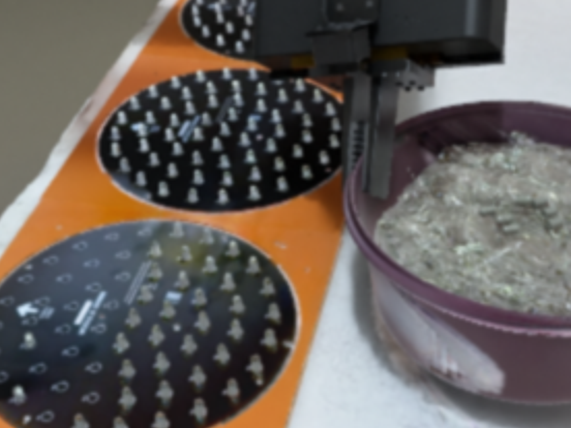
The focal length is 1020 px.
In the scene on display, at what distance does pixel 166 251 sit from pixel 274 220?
0.243 ft

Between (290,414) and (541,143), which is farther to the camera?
(541,143)

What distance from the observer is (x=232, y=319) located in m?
0.59

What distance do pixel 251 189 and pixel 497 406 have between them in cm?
22.7

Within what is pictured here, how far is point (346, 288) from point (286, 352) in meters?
0.07

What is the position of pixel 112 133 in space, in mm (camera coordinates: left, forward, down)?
(127, 743, -59)

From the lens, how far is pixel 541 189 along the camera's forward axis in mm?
572

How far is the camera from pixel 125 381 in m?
0.56

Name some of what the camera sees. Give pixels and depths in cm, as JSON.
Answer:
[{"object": "purple bowl", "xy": [559, 362], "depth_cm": 49.2}]

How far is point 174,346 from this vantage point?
0.58m

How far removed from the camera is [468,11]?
0.53 meters

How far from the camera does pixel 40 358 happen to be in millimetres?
572

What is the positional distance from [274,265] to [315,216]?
5.6cm

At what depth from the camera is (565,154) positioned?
1.972 feet

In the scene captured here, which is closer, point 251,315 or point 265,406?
point 265,406

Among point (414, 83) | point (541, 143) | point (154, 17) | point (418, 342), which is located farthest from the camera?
point (154, 17)

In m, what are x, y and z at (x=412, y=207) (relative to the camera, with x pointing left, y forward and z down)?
(-0.072, 0.581, -0.004)

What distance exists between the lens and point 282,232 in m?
0.66
